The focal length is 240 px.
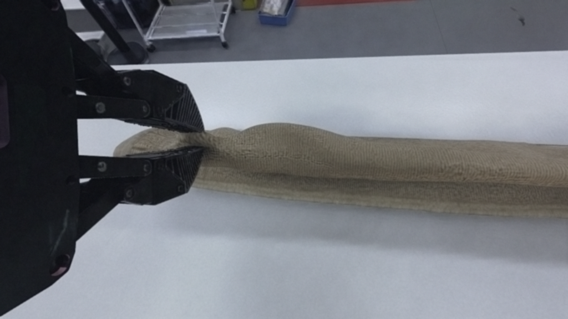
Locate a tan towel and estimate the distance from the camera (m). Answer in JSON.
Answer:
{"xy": [482, 191], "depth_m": 0.222}

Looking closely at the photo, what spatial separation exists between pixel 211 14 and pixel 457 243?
1.956m

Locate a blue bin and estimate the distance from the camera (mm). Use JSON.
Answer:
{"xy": [285, 21], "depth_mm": 1650}

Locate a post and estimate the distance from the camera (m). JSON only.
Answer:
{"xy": [127, 52], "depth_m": 1.635}

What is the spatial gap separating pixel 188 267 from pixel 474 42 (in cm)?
190.0

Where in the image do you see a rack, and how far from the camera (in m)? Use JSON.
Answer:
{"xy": [180, 20], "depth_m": 1.693}

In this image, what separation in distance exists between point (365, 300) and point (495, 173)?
14.1 cm

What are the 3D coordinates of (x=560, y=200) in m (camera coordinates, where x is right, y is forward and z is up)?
(0.245, 0.214, -0.037)

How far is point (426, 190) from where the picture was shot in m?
0.225

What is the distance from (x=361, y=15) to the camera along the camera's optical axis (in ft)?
5.448

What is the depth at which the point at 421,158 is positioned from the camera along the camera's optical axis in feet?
0.605

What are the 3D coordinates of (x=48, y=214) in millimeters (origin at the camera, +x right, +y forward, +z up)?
(-60, 62, -14)

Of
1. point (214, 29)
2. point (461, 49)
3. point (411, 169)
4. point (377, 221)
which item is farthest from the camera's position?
point (214, 29)

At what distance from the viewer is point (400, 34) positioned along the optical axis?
1.533 metres

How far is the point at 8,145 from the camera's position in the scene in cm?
5.3

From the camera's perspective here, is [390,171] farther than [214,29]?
No

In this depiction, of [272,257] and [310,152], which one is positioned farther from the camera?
[272,257]

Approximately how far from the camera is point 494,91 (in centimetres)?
29.1

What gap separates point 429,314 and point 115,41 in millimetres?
2040

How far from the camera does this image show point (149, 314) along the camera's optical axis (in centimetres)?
21.3

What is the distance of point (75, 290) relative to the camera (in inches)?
8.95
